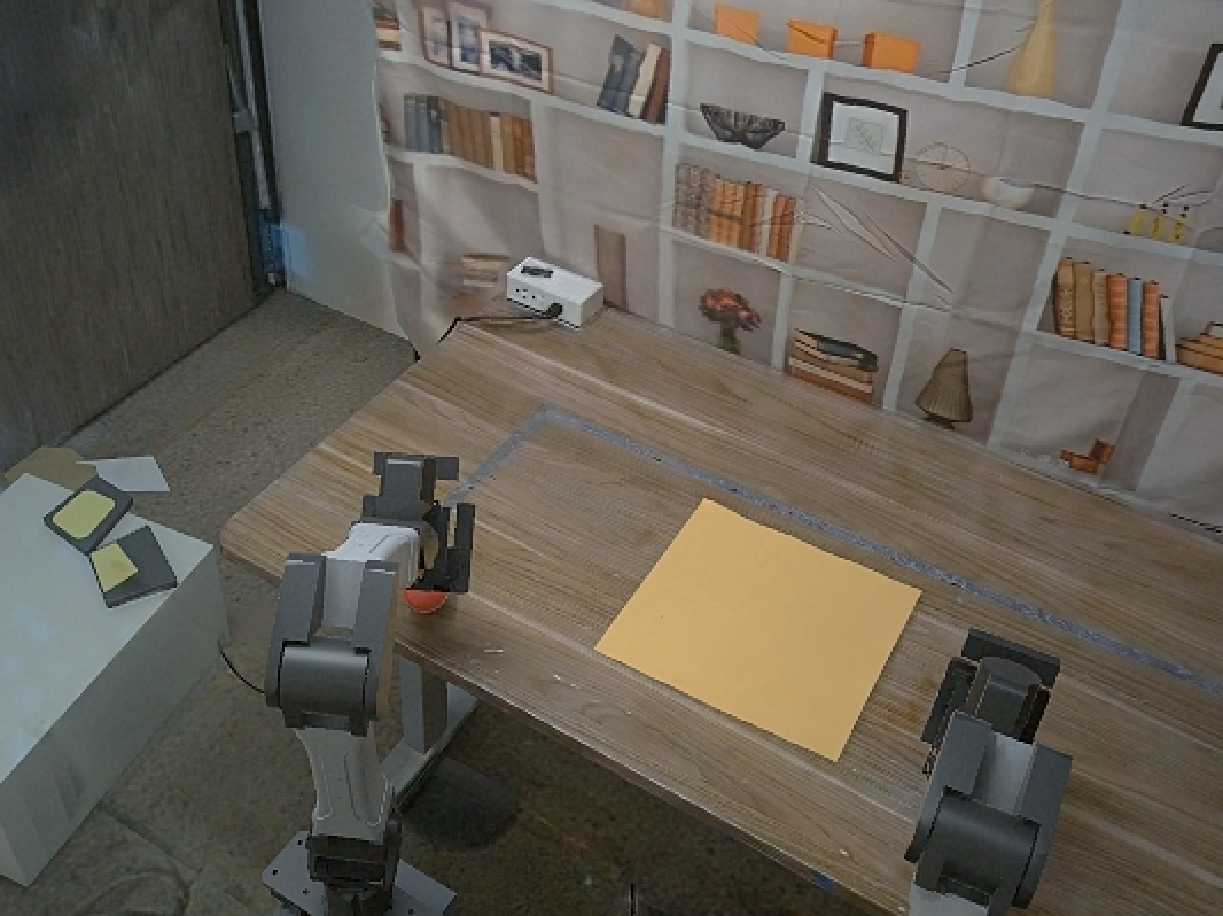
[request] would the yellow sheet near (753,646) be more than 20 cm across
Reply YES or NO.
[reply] YES.
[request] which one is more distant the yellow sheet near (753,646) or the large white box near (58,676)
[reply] the large white box
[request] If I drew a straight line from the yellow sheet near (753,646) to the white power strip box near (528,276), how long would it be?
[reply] Just about 75 cm.
